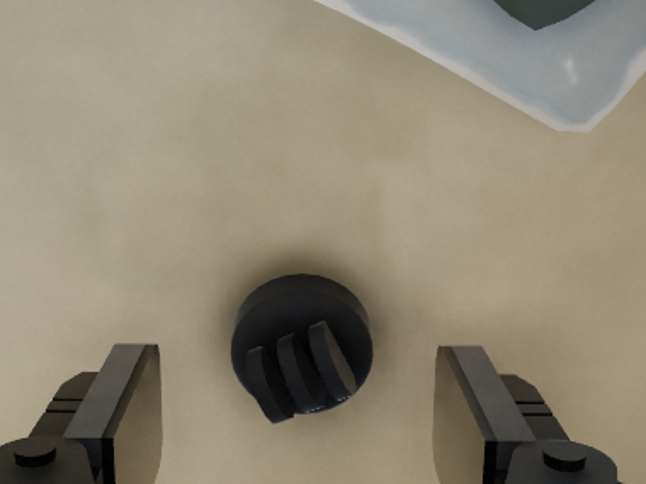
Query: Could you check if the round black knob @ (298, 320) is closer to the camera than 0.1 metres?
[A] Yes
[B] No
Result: B
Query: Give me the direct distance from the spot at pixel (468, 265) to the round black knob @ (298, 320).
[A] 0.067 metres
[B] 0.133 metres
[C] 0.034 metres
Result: C
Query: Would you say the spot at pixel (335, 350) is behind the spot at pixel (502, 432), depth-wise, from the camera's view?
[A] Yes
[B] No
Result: A
